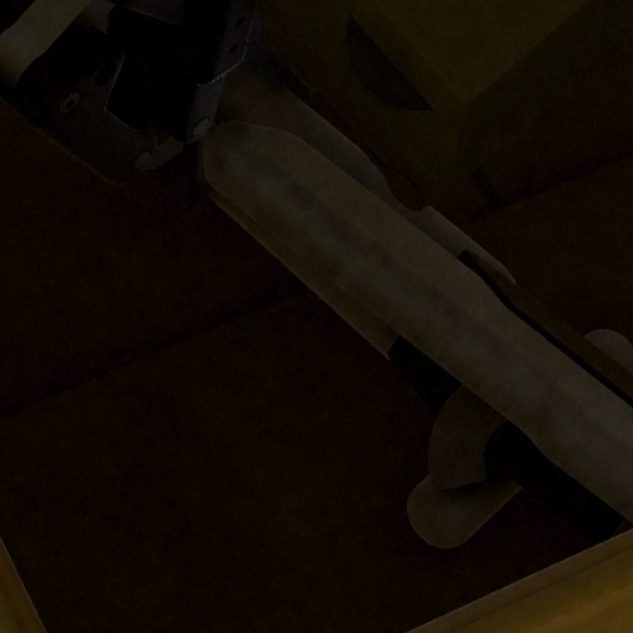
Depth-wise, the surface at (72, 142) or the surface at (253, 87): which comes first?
Of the surface at (72, 142) and the surface at (253, 87), the lower depth value goes to the surface at (72, 142).
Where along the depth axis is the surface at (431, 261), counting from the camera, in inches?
The surface at (431, 261) is at a depth of 20.0 in.
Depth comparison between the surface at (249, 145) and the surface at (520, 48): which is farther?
From the camera's viewpoint, the farther of the surface at (249, 145) and the surface at (520, 48) is the surface at (249, 145).
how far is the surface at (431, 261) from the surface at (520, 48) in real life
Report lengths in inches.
The segment joining the surface at (520, 48) and the surface at (431, 261) has a length of 5.0 in.
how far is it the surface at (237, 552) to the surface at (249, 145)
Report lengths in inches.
Between the surface at (237, 552) and the surface at (249, 145), the distance is 4.5 in.
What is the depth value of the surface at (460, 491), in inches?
The distance between the lens and the surface at (460, 491) is 20.7 in.
